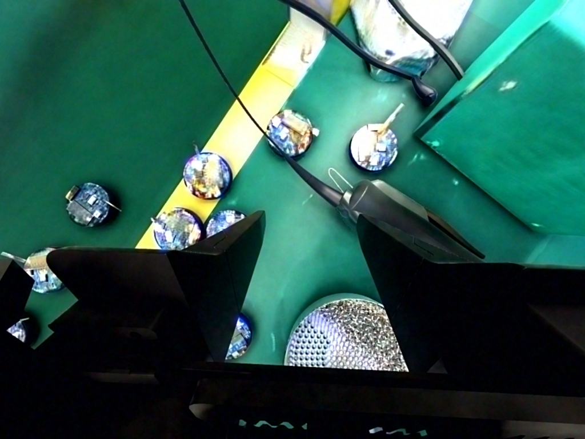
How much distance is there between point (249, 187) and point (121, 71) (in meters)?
0.192

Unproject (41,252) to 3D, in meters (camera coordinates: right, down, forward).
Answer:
(-0.249, 0.033, 0.174)

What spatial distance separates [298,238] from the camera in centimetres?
17.5

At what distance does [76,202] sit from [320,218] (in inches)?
9.60

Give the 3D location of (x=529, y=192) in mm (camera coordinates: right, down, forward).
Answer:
(190, -21, 141)

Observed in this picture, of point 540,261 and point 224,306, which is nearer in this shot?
point 224,306

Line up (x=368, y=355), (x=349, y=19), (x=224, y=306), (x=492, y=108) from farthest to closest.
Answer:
(x=349, y=19)
(x=368, y=355)
(x=492, y=108)
(x=224, y=306)

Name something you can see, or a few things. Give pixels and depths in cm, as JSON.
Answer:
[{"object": "round metal tray", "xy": [329, 352], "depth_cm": 16.2}, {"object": "round electronic disc", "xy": [382, 147], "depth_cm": 16.5}, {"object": "black cable", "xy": [455, 65], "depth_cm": 16.0}, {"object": "dark tool cord", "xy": [313, 182], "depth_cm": 14.6}]

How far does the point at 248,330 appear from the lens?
0.162 metres

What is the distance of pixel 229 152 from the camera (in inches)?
7.03

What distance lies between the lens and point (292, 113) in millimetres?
168

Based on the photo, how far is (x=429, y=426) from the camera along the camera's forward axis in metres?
0.028

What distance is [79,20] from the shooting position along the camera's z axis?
19.4 centimetres

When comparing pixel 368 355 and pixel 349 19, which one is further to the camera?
pixel 349 19

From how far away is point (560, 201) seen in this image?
0.430 feet

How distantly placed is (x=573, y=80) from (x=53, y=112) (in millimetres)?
413

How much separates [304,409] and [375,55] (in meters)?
0.249

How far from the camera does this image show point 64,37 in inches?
7.62
